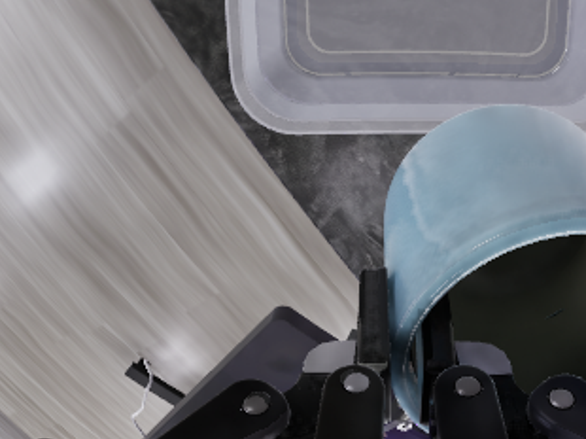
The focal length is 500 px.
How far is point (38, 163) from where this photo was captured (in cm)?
135.0

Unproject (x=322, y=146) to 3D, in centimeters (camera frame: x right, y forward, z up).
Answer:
(1.7, 29.0, 4.2)

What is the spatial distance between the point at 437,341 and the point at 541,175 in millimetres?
45

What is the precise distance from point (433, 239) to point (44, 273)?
1690 millimetres

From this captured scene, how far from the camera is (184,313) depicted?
4.985 ft

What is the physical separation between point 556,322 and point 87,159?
135.2 cm

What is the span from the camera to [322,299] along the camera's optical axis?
4.645 feet

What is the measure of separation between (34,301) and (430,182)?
1.799 metres

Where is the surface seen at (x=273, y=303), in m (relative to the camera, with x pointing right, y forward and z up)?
(-0.061, 1.448, -0.243)

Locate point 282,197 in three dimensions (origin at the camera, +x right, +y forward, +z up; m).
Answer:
(-0.027, 1.280, 0.055)

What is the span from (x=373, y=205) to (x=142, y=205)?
115.4cm

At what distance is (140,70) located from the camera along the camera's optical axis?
3.859 feet

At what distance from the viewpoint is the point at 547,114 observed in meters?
0.141

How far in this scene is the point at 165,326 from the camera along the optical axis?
1.560m

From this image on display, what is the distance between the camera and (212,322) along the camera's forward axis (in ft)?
4.985

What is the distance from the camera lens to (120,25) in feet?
3.703

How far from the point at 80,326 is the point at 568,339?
5.706ft

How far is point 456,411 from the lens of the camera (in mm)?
82
